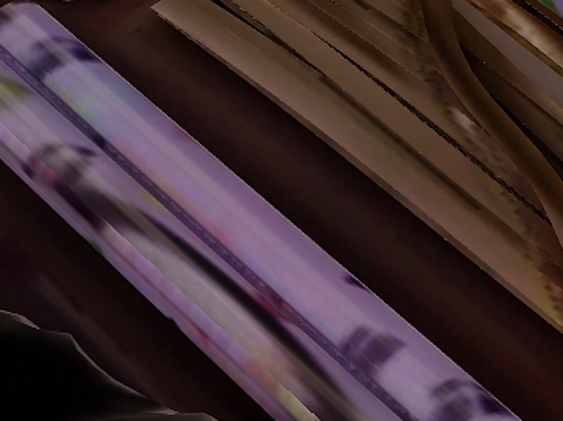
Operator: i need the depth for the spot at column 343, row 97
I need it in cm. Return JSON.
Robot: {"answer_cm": 100}
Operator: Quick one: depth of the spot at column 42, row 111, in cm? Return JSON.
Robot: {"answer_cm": 99}
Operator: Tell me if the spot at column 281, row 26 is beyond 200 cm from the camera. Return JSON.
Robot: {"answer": false}
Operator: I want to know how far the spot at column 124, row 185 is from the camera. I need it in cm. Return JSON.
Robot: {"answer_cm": 95}
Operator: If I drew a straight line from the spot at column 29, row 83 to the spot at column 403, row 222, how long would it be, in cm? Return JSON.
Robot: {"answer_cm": 17}
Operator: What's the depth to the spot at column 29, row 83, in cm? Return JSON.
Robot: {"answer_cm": 103}
